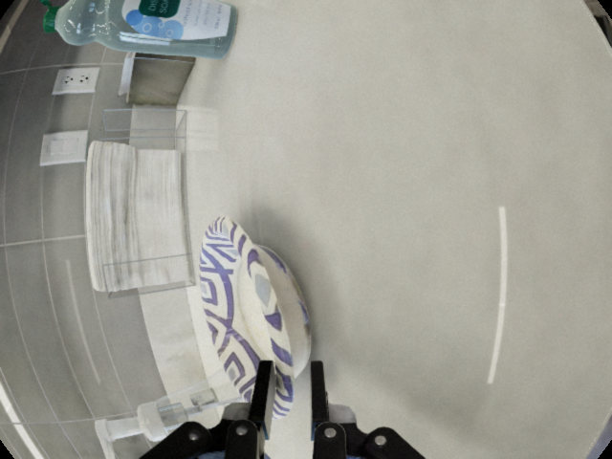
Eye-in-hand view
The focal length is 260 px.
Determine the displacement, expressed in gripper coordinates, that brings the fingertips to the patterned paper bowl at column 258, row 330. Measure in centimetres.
Move 3.4 centimetres to the left, 4.0 centimetres down and 8.1 centimetres forward.
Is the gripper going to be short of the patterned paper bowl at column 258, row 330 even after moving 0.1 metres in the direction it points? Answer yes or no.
no
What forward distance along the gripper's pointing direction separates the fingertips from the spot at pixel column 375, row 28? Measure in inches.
The spot at pixel column 375, row 28: 1.0 inches.
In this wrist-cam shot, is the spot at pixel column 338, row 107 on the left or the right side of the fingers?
I'm going with right.
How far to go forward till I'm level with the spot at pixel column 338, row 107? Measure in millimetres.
Still 39 millimetres.
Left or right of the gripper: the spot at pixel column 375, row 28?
Right!
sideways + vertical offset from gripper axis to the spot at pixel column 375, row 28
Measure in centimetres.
To center the spot at pixel column 375, row 28 on the tool axis, the gripper moves 4.0 centimetres to the right and 17.1 centimetres up.
